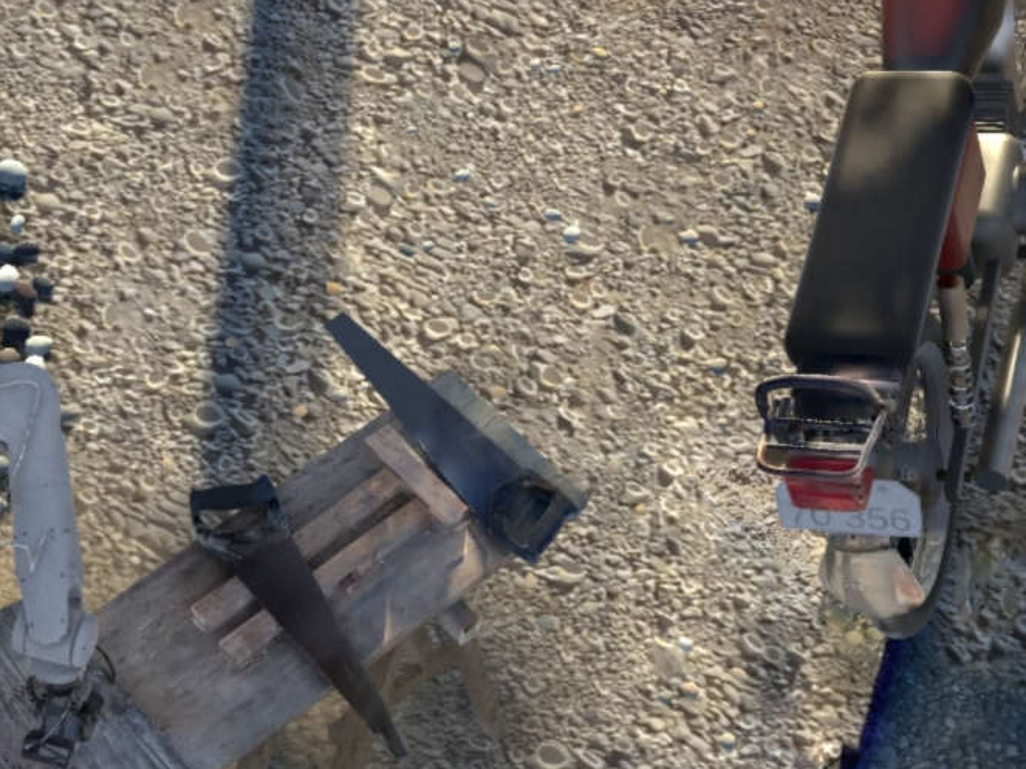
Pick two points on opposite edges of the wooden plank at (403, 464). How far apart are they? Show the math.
True size ≈ 19.8 cm
Opposite edges: (373, 433), (458, 523)
Size in pixels = √((458 − 373)² + (523 − 433)²) = 124 px
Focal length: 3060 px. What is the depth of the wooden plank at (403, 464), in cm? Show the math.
Distance from the camera = focal length × true size / size in pixels = 3060 × 19.8 / 124 = 488.6 cm
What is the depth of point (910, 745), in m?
5.32
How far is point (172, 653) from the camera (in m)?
4.49
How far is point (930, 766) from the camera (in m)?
5.30
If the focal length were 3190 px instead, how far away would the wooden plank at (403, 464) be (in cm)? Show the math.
Distance from the camera = focal length × true size / size in pixels = 3190 × 19.8 / 124 = 509.4 cm
